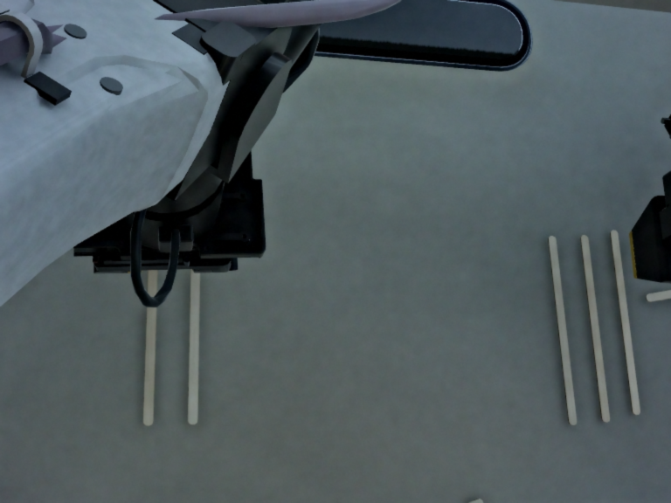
Identify whichever of the wooden stick at (601, 396) and the spot at pixel (55, 112) lies farther from the camera.
the wooden stick at (601, 396)
closer one? the spot at pixel (466, 43) / the spot at pixel (4, 500)
the spot at pixel (4, 500)
So how much further back is the spot at pixel (619, 123) than the spot at pixel (99, 340), then? Roughly is fine.
0.13 meters
What is the direct line distance between the spot at pixel (619, 123) and the wooden stick at (601, 396)? Roughly is fine.
0.22 meters
how far apart the spot at pixel (160, 157) and the spot at pixel (4, 500)
Roughly is fine.
0.35 meters
